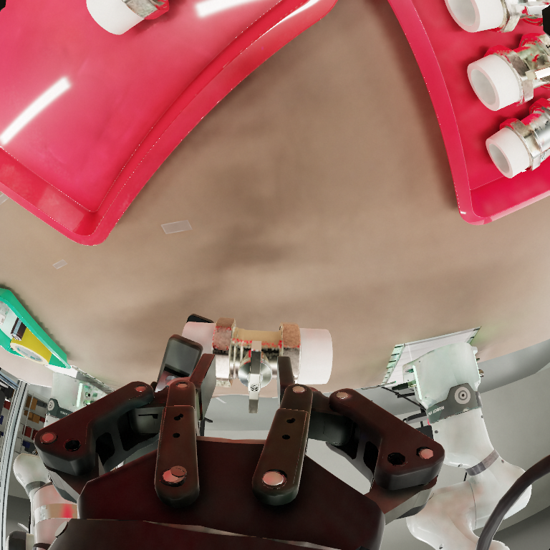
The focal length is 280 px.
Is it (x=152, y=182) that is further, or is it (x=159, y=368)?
(x=159, y=368)

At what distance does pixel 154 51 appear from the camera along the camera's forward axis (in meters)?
0.15

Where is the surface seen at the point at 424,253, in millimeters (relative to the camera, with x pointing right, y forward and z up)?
(184, 316, 26)

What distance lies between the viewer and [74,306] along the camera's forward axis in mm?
404

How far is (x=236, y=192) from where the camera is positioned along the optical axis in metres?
0.25

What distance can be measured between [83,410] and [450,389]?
56.7 centimetres

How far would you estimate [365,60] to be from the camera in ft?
0.52

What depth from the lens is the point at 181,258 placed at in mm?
319

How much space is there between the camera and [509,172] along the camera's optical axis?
0.17 metres

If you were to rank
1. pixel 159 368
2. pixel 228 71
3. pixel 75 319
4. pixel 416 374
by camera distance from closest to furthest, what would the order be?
pixel 228 71
pixel 75 319
pixel 416 374
pixel 159 368

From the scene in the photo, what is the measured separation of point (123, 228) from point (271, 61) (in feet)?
0.74

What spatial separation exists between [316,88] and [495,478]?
2.035ft

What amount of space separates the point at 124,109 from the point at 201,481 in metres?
0.25

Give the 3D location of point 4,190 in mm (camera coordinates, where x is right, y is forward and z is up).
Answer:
(-278, 188, 87)

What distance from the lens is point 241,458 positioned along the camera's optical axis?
7.4 centimetres

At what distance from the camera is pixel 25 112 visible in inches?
6.22

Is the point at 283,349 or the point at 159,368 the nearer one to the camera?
the point at 283,349

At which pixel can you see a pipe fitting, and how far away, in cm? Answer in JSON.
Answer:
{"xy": [503, 84], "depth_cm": 11.8}
